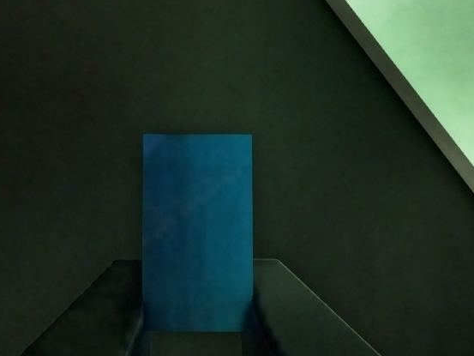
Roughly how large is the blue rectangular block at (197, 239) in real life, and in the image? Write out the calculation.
Real size ≈ 2.1 cm
Edge pixels: (197, 134), (197, 331)
Size in pixels = 331 - 134 = 197 px
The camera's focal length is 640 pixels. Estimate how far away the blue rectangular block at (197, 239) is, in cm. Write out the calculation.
Distance = focal length · real size / size in pixels = 640 · 2.1 / 197 = 6.8 cm
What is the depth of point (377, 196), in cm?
11.1
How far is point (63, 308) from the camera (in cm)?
10.9
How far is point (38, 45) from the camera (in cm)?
11.3
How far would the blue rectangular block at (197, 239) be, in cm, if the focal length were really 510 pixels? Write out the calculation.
Distance = focal length · real size / size in pixels = 510 · 2.1 / 197 = 5.4 cm
